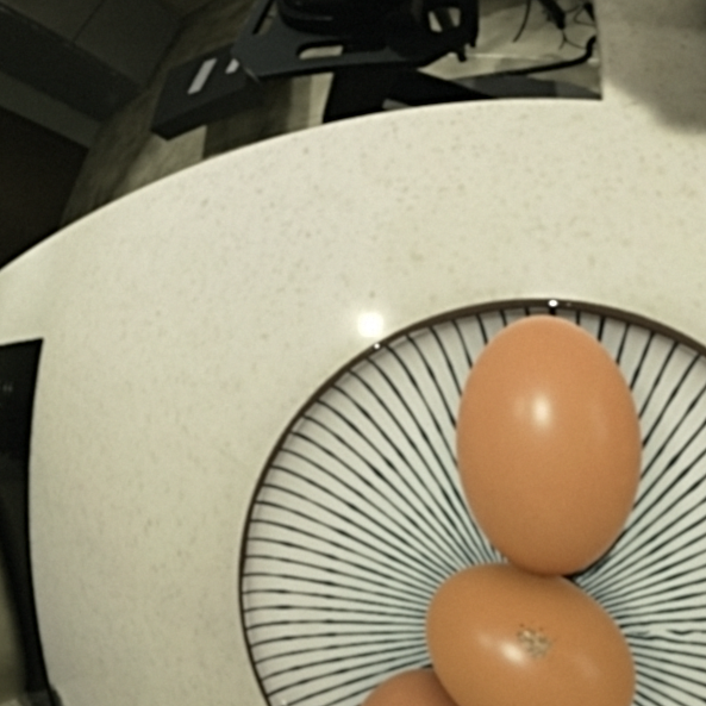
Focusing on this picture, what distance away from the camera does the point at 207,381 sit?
0.197 meters

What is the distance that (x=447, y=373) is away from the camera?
121mm

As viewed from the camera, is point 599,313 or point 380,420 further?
point 380,420

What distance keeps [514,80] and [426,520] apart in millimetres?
1052

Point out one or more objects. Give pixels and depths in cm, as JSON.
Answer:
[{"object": "brown egg", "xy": [518, 688], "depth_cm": 6.4}]

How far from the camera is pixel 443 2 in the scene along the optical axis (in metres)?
0.223

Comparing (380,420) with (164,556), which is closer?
(380,420)

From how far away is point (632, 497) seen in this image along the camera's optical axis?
2.84 inches

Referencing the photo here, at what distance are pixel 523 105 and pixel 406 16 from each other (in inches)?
4.66

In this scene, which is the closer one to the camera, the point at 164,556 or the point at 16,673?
the point at 164,556

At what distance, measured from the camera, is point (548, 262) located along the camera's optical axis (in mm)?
134

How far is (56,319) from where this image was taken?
309 millimetres

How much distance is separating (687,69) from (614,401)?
0.167 meters

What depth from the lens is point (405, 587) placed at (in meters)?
0.122

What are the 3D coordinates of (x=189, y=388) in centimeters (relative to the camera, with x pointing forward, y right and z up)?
(20.3, -7.8, -1.4)

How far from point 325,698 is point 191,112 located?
5.563 ft

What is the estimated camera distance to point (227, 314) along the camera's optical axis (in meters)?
0.199

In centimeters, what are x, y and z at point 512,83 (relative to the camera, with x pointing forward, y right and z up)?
(84.8, 32.1, 63.6)
